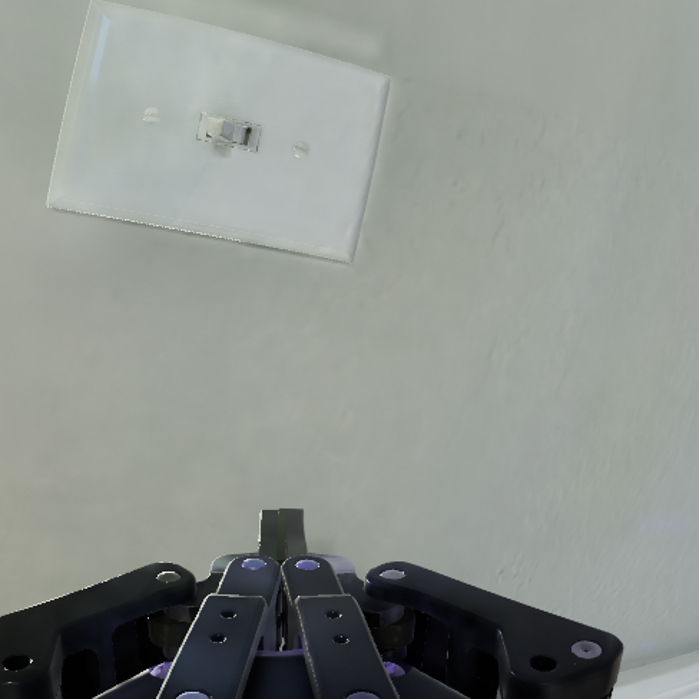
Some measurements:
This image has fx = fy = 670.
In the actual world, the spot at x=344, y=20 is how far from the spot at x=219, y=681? 24.9 cm
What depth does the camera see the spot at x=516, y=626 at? 11.8 cm
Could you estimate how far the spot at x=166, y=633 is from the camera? 13.3 cm
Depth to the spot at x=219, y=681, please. 9.3 cm
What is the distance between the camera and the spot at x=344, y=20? 25.7 cm
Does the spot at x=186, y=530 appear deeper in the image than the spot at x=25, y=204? Yes
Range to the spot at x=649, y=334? 37.2 cm
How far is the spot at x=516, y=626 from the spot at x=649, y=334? 29.9 cm
